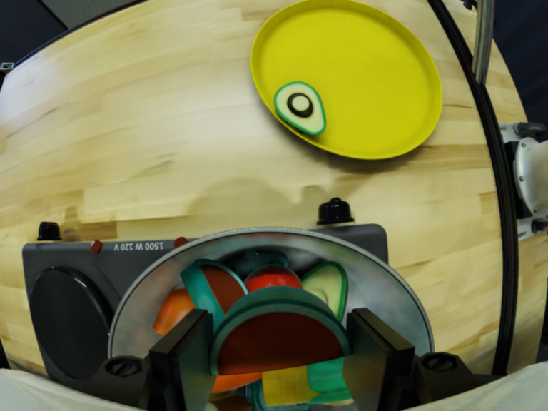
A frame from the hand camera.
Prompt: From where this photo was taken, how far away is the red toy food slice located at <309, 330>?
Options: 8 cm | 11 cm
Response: 8 cm

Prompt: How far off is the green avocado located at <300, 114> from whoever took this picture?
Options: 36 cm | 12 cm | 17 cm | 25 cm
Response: 25 cm

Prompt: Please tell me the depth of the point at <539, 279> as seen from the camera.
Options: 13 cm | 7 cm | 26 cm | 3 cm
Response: 26 cm

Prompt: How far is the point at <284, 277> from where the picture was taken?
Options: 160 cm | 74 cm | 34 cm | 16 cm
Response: 16 cm

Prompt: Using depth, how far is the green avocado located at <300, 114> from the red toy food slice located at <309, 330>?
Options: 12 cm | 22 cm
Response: 22 cm

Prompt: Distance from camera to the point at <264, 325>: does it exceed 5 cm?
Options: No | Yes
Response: Yes

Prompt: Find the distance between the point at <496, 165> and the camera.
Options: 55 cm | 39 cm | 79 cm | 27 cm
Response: 27 cm

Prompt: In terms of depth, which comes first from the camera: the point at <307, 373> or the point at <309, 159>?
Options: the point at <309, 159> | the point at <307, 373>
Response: the point at <307, 373>

